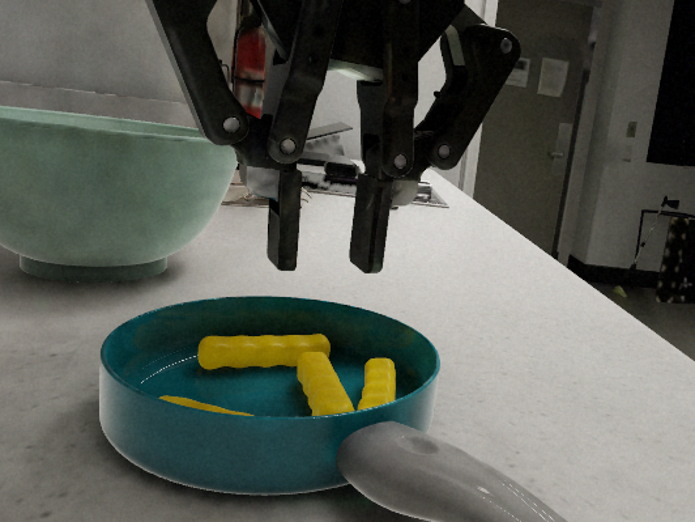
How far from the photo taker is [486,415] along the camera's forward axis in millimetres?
229

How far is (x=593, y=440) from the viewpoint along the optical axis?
0.702 feet

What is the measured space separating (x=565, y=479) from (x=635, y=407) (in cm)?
8.0

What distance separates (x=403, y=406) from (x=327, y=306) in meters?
0.10

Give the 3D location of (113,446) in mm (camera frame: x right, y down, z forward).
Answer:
(-70, 57, 194)

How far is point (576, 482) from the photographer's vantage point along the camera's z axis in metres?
0.19

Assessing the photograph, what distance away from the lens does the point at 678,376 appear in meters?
0.28

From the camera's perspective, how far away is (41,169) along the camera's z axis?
30.4 cm

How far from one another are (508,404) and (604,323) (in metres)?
0.16

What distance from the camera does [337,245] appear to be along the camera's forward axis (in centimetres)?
52.9

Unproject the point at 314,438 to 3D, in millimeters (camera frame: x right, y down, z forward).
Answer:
(-8, 49, 166)

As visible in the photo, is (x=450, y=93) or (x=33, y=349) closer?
(x=450, y=93)

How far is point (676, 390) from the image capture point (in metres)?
0.27

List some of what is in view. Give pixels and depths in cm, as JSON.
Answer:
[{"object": "green bowl", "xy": [59, 190], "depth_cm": 31.0}]

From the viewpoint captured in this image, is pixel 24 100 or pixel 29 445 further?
pixel 24 100

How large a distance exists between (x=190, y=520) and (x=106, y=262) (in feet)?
0.71

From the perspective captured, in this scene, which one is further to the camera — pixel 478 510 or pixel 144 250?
pixel 144 250

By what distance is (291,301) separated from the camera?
0.895ft
